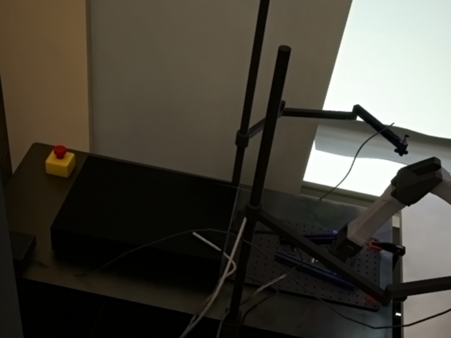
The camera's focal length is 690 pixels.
From where the picture was taken, the emergency stop button is about 2.2 m away.
